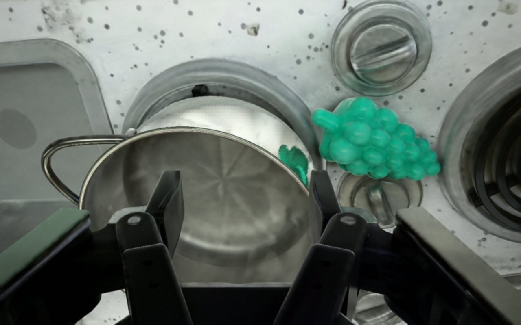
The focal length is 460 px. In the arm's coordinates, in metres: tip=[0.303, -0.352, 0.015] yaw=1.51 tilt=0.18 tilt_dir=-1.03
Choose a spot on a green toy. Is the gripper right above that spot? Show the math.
Green toy: pixel (368, 129)
Where the gripper would land: (268, 119)
Offset right in the picture ≈ 0.053 m
Offset up in the picture ≈ -0.003 m
Picture right, in the arm's axes = (cos(yaw), sin(yaw)) = (cos(1.51), sin(1.51)) = (0.061, 0.998)
Picture up, in the arm's axes = (-sin(yaw), cos(yaw)) = (-0.998, 0.061)
Move = offset right · picture right + offset up · picture up = 0.053 · (0.061, 0.998) + (-0.003) · (-0.998, 0.061) = (0.006, 0.053) m
Goal = tip + move = (0.303, -0.352) + (0.006, 0.053) = (0.309, -0.299) m
Distance to move = √(0.006² + 0.053²) = 0.053 m
Lined up (within 0.02 m)? 0.053 ≥ 0.02, so no
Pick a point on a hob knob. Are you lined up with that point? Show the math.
Hob knob: pixel (376, 52)
Where the gripper would land: (268, 119)
Offset right in the picture ≈ 0.054 m
Offset up in the picture ≈ 0.032 m
Picture right, in the arm's axes = (cos(yaw), sin(yaw)) = (cos(1.51), sin(1.51)) = (0.061, 0.998)
Picture up, in the arm's axes = (-sin(yaw), cos(yaw)) = (-0.998, 0.061)
Move = offset right · picture right + offset up · picture up = 0.054 · (0.061, 0.998) + 0.032 · (-0.998, 0.061) = (-0.029, 0.056) m
Goal = tip + move = (0.303, -0.352) + (-0.029, 0.056) = (0.274, -0.296) m
Distance to move = √((-0.029)² + 0.056²) = 0.063 m
Lined up (within 0.02 m)? 0.063 ≥ 0.02, so no
